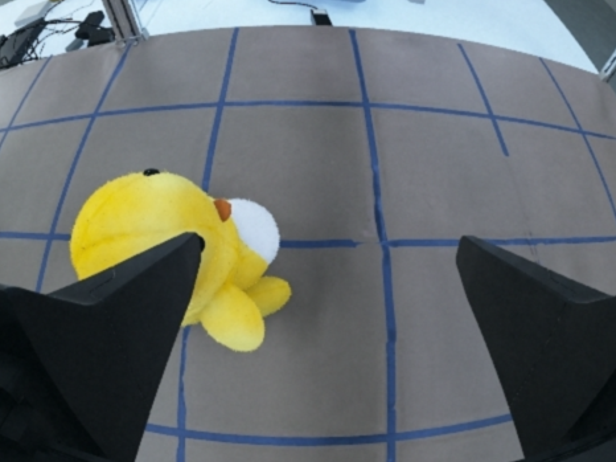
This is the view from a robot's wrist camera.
(1) How far is the surface at <409, 335> from me, looking through this camera? Reply in plain English.
Solution: The surface at <409, 335> appears at a camera distance of 38.3 centimeters.
(2) In this picture, the surface at <206, 148> is left of the gripper or right? Reply in plain English.
Solution: Horizontally, the surface at <206, 148> is offset from the gripper to the left.
(3) What two moves in the plane normal to the approach direction would put the TCP in line with the surface at <409, 335>? Reply in plain English.
Solution: To line the gripper up with the surface at <409, 335>, it should move 11.6 centimeters to the right and 22.9 centimeters down.
(4) What is the projected distance from the fingertips to the surface at <206, 148> along the approach direction? Reply in plain English.
Solution: The gripper's remaining advance to be level with the surface at <206, 148> is 39.7 centimeters.
